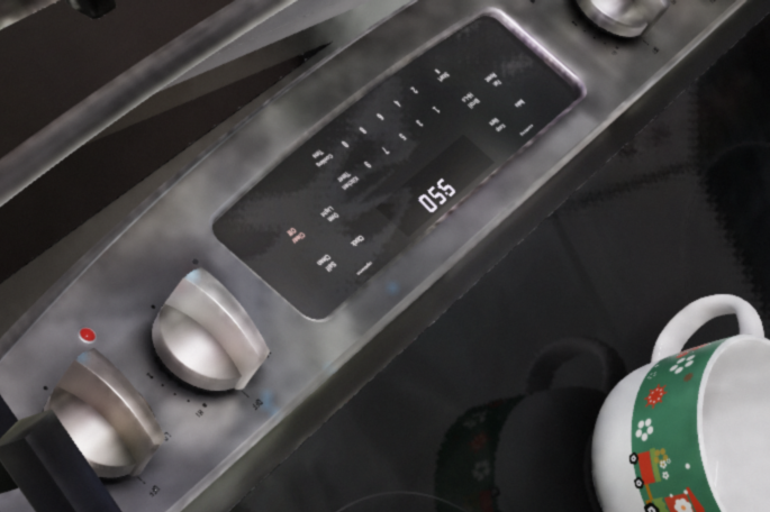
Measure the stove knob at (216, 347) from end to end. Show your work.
True size ≈ 5.3 cm
Opposite edges: (167, 298), (249, 380)
Size in the image = √((249 − 167)² + (380 − 298)²) = 116 px
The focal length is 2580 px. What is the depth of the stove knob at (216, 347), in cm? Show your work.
Depth = focal length × true size ÷ size in the image = 2580 × 5.3 ÷ 116 = 117.9 cm
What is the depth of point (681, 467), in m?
1.29
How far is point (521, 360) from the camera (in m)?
1.34
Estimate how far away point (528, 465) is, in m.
1.33
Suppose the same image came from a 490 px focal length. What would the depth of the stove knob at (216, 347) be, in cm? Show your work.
Depth = focal length × true size ÷ size in the image = 490 × 5.3 ÷ 116 = 22.4 cm
